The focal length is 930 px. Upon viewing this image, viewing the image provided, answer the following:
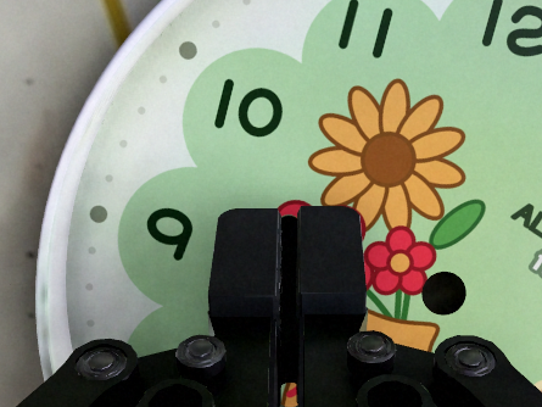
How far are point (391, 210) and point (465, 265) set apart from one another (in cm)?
1.5

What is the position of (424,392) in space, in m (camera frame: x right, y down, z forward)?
(0.015, 0.019, 0.091)

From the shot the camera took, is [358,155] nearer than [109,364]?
No

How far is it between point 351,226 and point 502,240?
0.127 feet

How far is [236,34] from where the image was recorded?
0.460 ft

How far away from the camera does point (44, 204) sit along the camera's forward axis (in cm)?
15.4

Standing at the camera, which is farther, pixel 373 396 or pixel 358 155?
pixel 358 155

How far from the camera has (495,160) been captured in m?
0.143

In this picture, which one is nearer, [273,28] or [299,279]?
[299,279]

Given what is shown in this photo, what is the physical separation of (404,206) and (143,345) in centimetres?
4.6

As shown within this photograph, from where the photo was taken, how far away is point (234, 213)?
4.67 inches

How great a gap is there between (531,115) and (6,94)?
8.3 cm

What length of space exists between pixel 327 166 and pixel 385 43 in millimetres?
20

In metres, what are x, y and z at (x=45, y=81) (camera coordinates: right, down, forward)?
(-0.036, -0.020, 0.153)

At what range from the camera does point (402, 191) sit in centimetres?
14.3

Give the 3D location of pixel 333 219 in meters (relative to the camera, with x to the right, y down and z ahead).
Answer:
(0.008, 0.002, 0.117)

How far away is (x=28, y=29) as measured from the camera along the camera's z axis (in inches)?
5.97

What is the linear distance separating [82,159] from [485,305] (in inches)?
2.58

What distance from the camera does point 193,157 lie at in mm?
142

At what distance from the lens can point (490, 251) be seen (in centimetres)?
14.4

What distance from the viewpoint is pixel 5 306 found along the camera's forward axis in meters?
0.155
